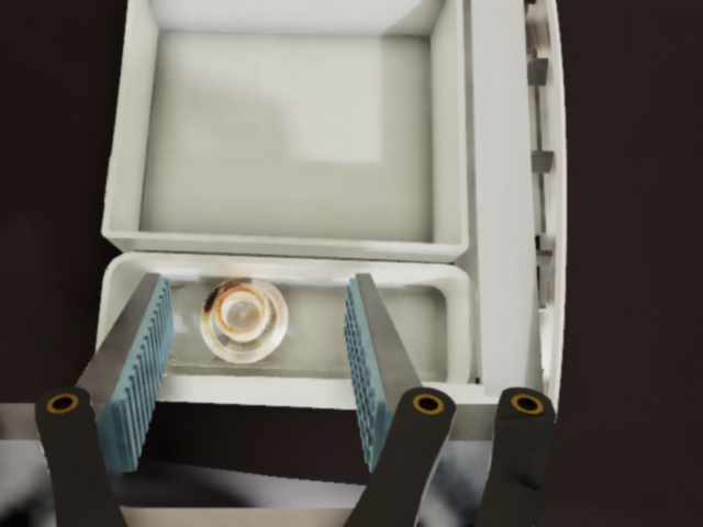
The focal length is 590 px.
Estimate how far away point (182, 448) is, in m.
0.227
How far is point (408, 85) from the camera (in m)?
0.244
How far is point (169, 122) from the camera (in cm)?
24.3
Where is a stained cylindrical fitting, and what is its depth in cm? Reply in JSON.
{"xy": [248, 331], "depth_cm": 19.3}
